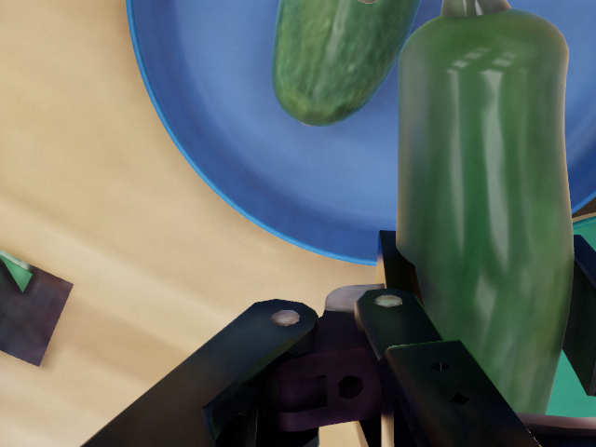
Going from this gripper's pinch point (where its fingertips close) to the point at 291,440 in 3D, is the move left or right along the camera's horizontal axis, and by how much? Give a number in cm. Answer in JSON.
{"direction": "left", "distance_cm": 4.4}

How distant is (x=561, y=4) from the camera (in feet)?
0.768

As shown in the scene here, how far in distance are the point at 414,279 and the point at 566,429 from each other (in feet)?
0.167

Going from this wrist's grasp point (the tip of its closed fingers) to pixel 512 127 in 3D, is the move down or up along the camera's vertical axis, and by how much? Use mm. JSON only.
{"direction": "up", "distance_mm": 28}

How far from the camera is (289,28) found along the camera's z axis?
0.686 ft

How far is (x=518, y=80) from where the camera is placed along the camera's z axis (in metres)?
0.126

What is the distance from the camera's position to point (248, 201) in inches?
10.01

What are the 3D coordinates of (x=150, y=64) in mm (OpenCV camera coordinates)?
(-51, -55, 235)

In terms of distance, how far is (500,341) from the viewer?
14.0cm

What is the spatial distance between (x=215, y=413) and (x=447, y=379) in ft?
0.107

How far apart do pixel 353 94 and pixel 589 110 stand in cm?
9.3

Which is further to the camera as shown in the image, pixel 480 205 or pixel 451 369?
pixel 480 205

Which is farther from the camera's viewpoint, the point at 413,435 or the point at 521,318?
the point at 521,318

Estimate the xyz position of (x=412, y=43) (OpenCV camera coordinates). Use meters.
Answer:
(0.023, -0.036, 0.136)

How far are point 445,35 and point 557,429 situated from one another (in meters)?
0.074

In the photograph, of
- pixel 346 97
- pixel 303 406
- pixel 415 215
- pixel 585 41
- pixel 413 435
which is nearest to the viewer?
pixel 413 435

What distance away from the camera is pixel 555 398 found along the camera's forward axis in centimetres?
29.5

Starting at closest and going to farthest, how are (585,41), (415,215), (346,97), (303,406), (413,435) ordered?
(413,435) < (303,406) < (415,215) < (346,97) < (585,41)

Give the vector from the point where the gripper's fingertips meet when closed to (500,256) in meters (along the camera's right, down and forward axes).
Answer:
(-0.003, -0.004, -0.036)

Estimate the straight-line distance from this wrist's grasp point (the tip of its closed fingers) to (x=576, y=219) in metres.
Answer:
0.101

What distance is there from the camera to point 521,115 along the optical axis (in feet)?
0.422

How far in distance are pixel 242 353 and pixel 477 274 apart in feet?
0.176

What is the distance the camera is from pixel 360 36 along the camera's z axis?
0.203 meters

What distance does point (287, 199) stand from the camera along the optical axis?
266 millimetres

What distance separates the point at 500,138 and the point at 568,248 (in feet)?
0.097

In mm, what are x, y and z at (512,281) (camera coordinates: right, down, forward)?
(42, 11, 135)

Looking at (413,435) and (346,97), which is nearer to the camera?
(413,435)
